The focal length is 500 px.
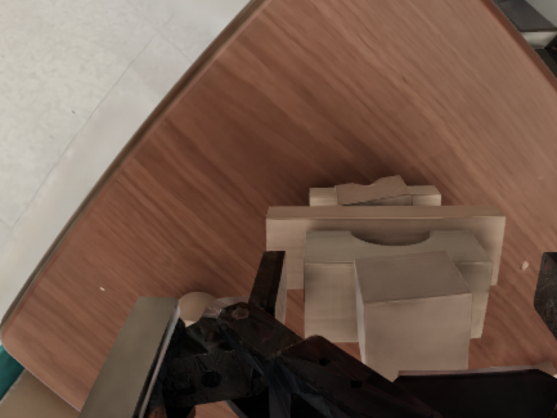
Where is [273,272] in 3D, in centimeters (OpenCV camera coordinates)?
(-0.2, 1.8, 14.0)

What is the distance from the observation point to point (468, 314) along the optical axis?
4.75 inches

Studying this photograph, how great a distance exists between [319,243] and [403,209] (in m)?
0.04

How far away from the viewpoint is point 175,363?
0.348 ft

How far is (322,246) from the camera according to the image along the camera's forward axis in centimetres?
16.4

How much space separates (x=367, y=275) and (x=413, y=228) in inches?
1.86

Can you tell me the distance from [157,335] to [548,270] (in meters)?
0.12

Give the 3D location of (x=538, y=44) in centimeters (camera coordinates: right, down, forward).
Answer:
(21.4, -13.7, 35.5)

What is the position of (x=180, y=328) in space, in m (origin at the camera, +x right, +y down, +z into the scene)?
(-0.022, 0.027, 0.107)

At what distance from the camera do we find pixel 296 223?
17.8 cm

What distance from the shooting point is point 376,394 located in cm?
7.9

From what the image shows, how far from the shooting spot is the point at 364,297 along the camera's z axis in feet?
0.41

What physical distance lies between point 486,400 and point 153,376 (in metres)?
0.06

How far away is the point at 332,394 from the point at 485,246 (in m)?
0.12

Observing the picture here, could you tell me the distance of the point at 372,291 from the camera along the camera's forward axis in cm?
12.7

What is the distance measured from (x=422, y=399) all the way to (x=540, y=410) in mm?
23

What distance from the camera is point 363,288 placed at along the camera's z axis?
0.13m

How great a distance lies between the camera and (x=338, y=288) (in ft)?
0.50
